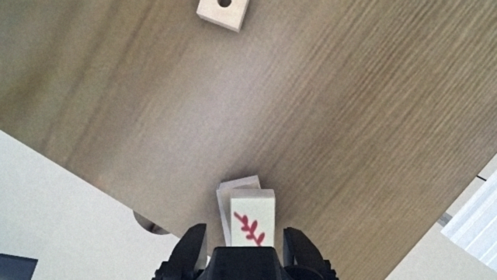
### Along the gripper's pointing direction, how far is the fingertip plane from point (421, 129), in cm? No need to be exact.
approximately 4 centimetres

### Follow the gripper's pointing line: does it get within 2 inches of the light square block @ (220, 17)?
no

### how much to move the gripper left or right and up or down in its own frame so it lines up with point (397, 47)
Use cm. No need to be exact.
right: 11 centimetres, then up: 13 centimetres

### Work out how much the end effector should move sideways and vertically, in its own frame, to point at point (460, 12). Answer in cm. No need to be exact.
right: 15 centimetres, then up: 16 centimetres

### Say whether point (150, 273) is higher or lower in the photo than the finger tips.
lower

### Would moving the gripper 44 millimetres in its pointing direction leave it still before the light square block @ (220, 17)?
no

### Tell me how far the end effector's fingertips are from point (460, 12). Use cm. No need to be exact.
approximately 22 centimetres

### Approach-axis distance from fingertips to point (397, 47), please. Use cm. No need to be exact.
approximately 4 centimetres

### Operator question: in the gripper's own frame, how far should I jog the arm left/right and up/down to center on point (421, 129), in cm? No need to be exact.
right: 14 centimetres, then up: 7 centimetres

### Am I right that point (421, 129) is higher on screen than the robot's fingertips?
yes

